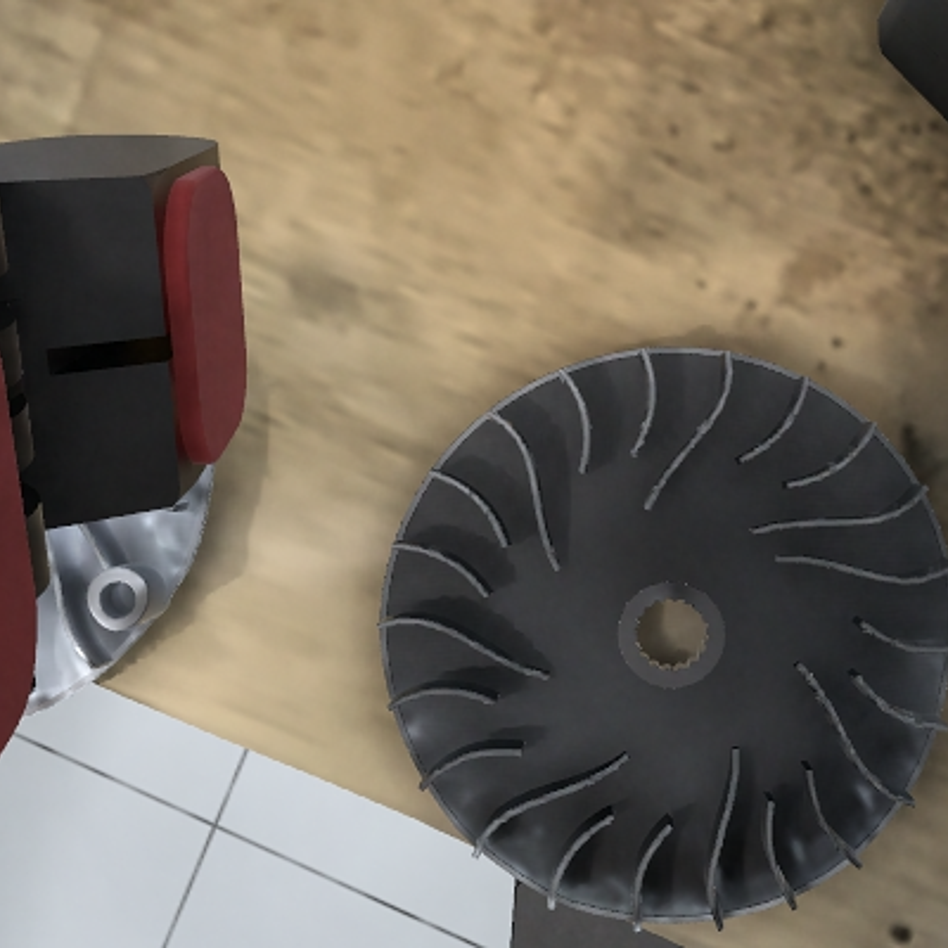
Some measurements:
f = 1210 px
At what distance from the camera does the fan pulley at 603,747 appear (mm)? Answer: Roughly 261 mm.
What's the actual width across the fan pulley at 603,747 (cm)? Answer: Roughly 12.3 cm.
